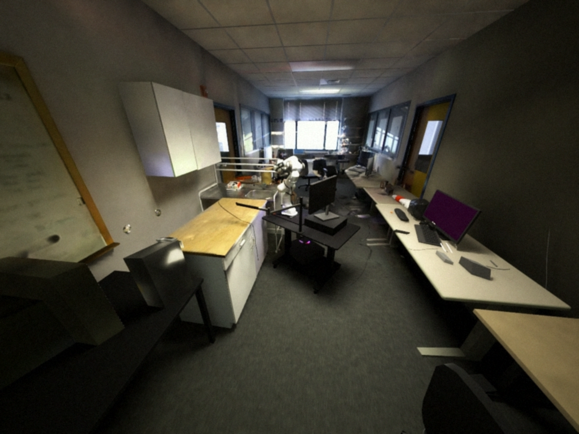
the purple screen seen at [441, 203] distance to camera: 6.6 feet.
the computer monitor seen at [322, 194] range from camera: 6.0 feet.
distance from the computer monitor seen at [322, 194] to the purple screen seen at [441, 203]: 4.4 feet.
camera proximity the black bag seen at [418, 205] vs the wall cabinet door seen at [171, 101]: The wall cabinet door.
